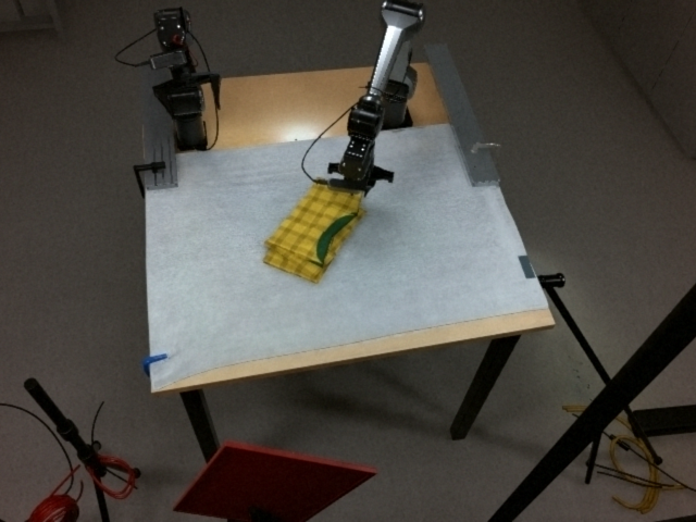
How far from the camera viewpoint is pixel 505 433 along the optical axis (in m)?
2.112

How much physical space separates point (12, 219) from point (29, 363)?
0.667 meters

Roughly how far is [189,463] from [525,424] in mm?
1084

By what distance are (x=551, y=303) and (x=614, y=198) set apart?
64.5 cm

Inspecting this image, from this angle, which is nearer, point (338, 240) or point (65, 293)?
point (338, 240)

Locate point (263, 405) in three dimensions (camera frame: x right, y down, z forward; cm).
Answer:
(-27.7, 47.3, 212.4)

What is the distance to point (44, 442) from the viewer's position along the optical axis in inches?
79.28

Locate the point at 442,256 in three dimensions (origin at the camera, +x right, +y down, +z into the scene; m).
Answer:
(0.225, -0.012, 1.555)

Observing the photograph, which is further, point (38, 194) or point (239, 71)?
point (239, 71)

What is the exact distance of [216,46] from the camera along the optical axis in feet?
10.533

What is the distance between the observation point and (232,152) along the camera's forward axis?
67.72 inches

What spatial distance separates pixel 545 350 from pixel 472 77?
4.873 feet

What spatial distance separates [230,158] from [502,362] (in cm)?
88.3

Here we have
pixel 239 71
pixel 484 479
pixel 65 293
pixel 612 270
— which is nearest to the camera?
pixel 484 479

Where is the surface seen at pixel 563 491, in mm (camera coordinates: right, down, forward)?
(665, 709, 2013)

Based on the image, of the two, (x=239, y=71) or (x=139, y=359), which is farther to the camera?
(x=239, y=71)

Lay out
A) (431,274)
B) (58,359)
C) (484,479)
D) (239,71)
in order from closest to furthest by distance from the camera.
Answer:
(431,274) → (484,479) → (58,359) → (239,71)

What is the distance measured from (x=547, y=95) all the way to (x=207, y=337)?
233.3 cm

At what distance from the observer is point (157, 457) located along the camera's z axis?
2005 millimetres

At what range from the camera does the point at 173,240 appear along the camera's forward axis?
5.054ft

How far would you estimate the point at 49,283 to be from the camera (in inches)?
92.71

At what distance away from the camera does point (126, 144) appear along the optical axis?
2786 millimetres

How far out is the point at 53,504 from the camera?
1.563 metres
